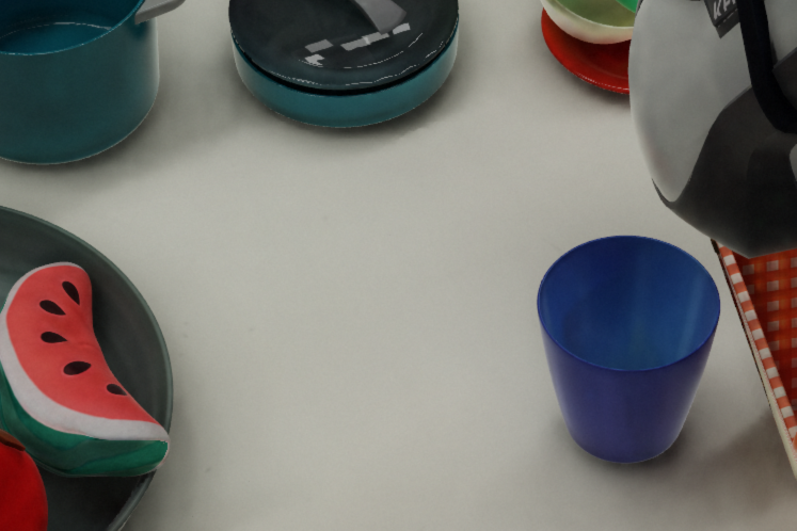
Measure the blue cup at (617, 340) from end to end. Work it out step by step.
Physical size ≈ 9.8 cm
Edges: (586, 452), (647, 238)
Apparent size = √((647 − 586)² + (452 − 238)²) = 223 px
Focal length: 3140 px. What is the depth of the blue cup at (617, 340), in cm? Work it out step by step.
Distance = focal length × physical size ÷ apparent size = 3140 × 9.8 ÷ 223 = 138.0 cm
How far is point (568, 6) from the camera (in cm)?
156.4
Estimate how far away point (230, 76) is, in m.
1.560
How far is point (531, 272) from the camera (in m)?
1.459
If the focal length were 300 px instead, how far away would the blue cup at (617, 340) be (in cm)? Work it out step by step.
Distance = focal length × physical size ÷ apparent size = 300 × 9.8 ÷ 223 = 13.2 cm
